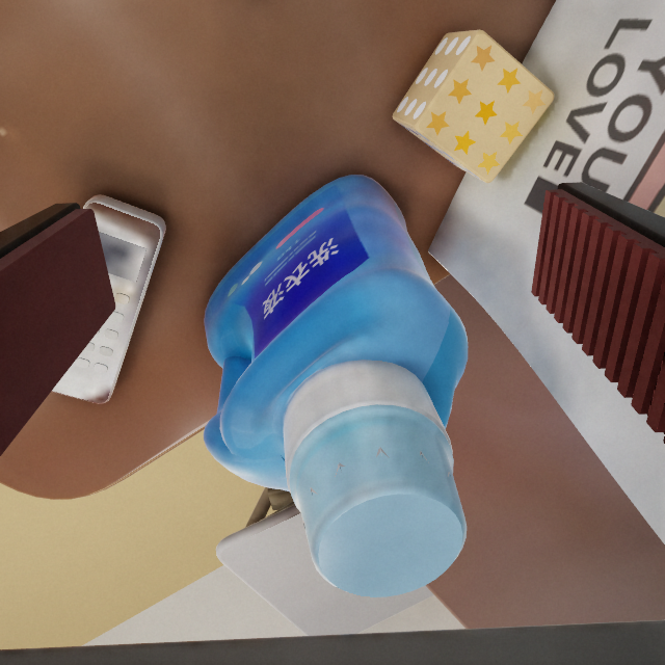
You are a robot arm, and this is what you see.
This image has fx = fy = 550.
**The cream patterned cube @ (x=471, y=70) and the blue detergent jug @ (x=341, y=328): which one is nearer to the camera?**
The blue detergent jug

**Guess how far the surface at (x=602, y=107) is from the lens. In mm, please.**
Roughly 267 mm

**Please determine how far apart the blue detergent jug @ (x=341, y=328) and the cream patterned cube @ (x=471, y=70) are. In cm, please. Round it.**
Roughly 16 cm

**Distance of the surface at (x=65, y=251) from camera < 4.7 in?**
Yes

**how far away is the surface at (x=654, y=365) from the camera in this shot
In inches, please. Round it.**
Roughly 3 in

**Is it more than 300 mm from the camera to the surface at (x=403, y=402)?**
No

